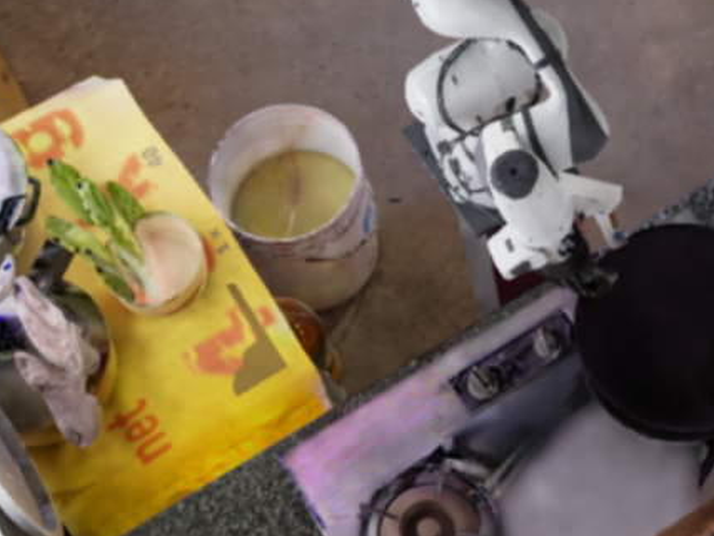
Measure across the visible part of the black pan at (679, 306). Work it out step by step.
Actual size ≈ 30.2 cm
Edges: (664, 428), (705, 225)
Size in the image = sqrt((705 - 664)^2 + (428 - 225)^2) = 207 px
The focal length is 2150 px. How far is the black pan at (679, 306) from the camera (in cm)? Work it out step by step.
Distance = focal length * actual size / size in the image = 2150 * 30.2 / 207 = 313.7 cm
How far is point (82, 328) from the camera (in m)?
3.61
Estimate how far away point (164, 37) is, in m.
4.66
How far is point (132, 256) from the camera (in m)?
3.70
